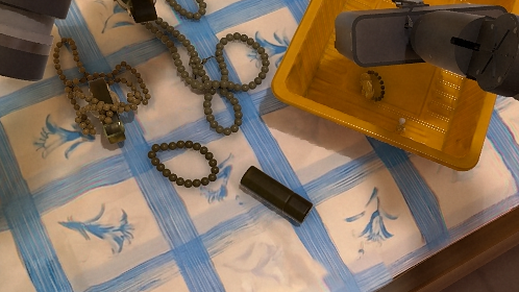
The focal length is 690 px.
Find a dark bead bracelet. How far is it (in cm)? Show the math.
Pixel: (151, 155)
Opposite edges: (151, 163), (216, 163)
Size in the image = 216 - 151 = 65 px
True size ≈ 6.4 cm
Depth = focal length · true size / size in the image = 690 · 6.4 / 65 = 67.9 cm
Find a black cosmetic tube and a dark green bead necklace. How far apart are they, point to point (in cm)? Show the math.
Black cosmetic tube: at (261, 188), depth ≈ 67.4 cm
Dark green bead necklace: at (224, 78), depth ≈ 73.4 cm
Difference in the image plane ≈ 12.0 cm
Depth difference = 73.4 - 67.4 = 6.0 cm
Distance = √(difference in the image plane² + depth difference²) = √(12.0² + 6.0²) = 13.4 cm
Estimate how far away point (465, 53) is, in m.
0.507
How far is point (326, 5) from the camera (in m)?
0.742
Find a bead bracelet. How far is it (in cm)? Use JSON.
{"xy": [364, 82], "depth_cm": 75.3}
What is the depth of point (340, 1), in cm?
78.5
